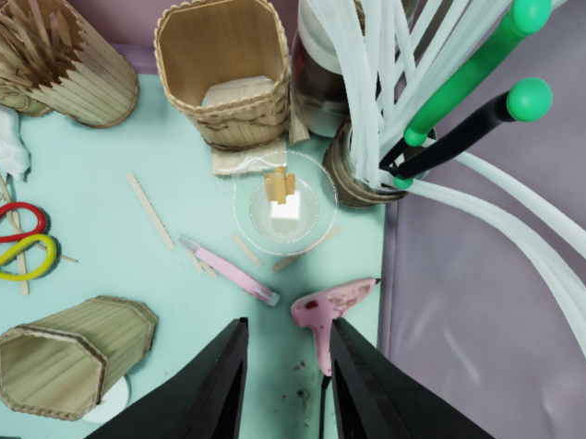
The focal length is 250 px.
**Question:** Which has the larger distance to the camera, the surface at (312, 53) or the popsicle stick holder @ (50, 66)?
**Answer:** The popsicle stick holder @ (50, 66)

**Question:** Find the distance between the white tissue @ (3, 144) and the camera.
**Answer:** 315 mm

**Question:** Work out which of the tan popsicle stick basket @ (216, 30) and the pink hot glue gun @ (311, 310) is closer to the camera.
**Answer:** The tan popsicle stick basket

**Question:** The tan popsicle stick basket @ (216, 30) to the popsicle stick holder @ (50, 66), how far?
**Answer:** 193 mm

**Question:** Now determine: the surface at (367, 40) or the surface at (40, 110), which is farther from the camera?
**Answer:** The surface at (40, 110)

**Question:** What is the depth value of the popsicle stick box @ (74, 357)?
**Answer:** 304 mm

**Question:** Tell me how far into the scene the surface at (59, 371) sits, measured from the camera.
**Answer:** 281 mm

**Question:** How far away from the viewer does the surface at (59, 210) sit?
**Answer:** 336 mm

